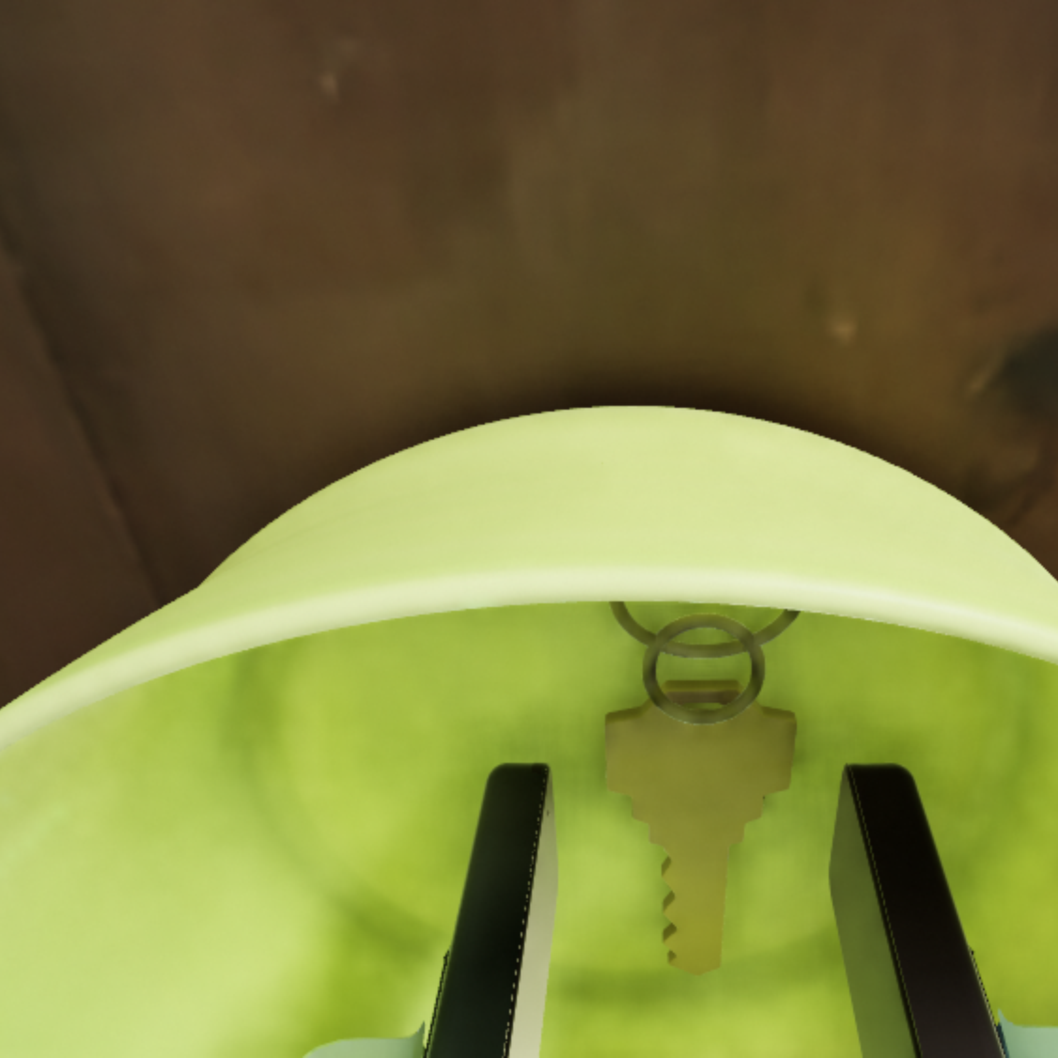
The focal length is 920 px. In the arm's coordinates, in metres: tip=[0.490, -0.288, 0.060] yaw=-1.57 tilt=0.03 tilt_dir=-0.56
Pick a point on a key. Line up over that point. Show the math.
Key: at (743, 762)
Going straight down, the gripper lands at: (693, 781)
Error right in the image ≈ 0.006 m
Error up in the image ≈ 0.003 m
Image right, in the arm's axes = (cos(yaw), sin(yaw)) = (cos(-1.57), sin(-1.57)) = (0.001, -1.000)
Image up, in the arm's axes = (-sin(yaw), cos(yaw)) = (1.000, 0.001)
Move = error right × image right + error up × image up = 0.006 × (0.001, -1.000) + 0.003 × (1.000, 0.001) = (0.003, -0.006) m
Goal = tip + move = (0.490, -0.288) + (0.003, -0.006) = (0.493, -0.294) m
Distance to move = √(0.003² + (-0.006)²) = 0.007 m
Lined up before moving (within 0.02 m)? 0.007 < 0.02, so yes
